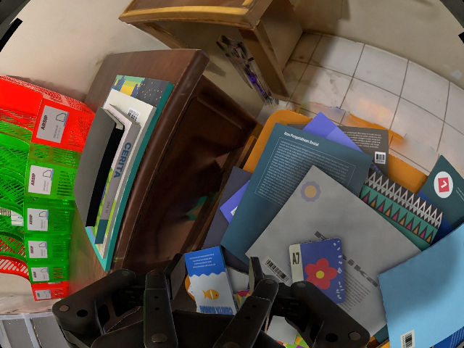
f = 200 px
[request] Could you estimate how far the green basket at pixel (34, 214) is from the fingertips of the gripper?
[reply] It measures 0.417 metres.
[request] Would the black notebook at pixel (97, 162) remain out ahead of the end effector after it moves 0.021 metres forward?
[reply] Yes
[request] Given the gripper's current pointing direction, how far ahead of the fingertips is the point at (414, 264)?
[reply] That'd be 0.013 metres.
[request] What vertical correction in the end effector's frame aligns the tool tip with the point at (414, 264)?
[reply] Shift 0.043 metres down.
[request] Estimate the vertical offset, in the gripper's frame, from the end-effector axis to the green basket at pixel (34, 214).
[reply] Move 0.011 metres down.
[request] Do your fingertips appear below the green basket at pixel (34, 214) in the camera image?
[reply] Yes.
